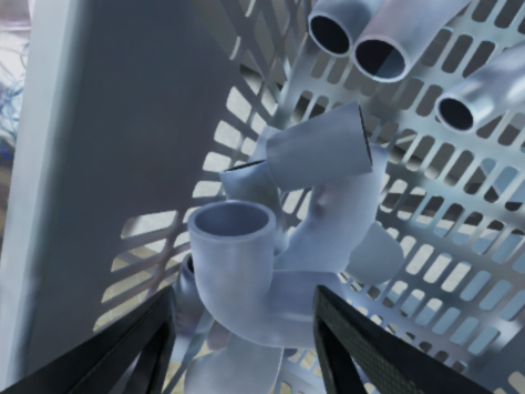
Input: how much further does the gripper need to advance to be level with the surface at column 381, row 125
Output: About 11.9cm.
Input: What distance along the pointing axis separates the jaws from the fitting at pixel column 311, row 151?
Output: About 4.9cm.
Input: For the fingers to point straight at the grey plastic elbow at pixel column 248, row 274, how much horizontal and vertical travel is needed?
Output: Right: 0.3cm and up: 0.4cm.
Input: Please report the distance between the fingertips and the surface at column 305, row 223.
Output: About 8.7cm.
Input: From where the fingers are now, what move reaches the surface at column 225, row 306? Give all three directions.
Output: Left: 1.0cm, down: 1.7cm and forward: 1.1cm.
Input: which direction should the robot hand go, and how much, to face the fitting at pixel column 311, row 151 straight on
Output: Right: 3.9cm and up: 5.8cm.
